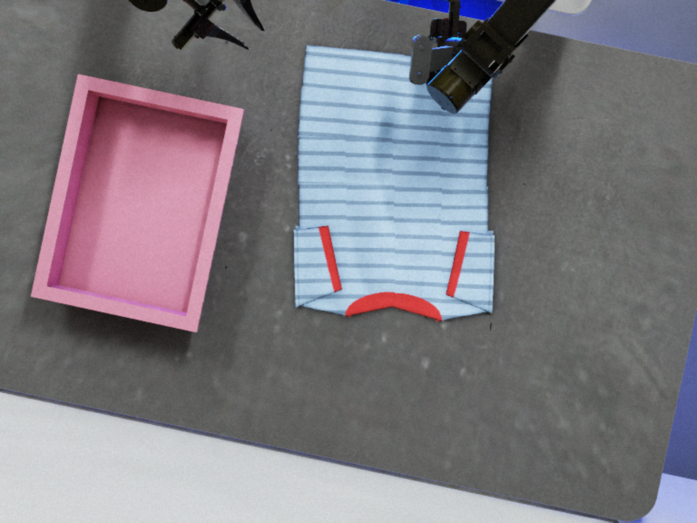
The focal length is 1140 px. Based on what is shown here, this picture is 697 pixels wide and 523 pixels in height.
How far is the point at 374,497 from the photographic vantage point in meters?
1.715

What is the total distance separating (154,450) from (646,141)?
94.5 cm

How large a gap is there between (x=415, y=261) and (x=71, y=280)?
0.580 meters

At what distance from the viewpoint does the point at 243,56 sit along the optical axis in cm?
192.1

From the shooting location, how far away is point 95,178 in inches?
75.70

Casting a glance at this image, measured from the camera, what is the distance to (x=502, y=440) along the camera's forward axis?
1.912m

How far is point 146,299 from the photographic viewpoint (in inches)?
75.64

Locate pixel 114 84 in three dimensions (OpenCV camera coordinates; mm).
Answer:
(-378, -286, 1848)

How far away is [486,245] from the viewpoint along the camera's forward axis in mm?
1903

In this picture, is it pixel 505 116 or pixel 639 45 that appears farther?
pixel 639 45

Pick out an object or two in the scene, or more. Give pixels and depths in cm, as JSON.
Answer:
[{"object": "tub", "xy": [140, 142], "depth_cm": 192.1}]

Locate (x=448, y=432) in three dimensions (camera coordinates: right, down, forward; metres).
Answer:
(0.168, 0.287, 1.914)

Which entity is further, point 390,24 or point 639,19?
point 639,19

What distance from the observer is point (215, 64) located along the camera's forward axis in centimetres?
192.2

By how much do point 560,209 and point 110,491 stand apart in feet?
2.938

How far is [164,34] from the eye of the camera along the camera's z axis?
1.924m

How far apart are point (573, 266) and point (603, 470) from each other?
1.132 ft

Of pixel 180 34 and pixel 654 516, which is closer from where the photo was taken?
pixel 180 34
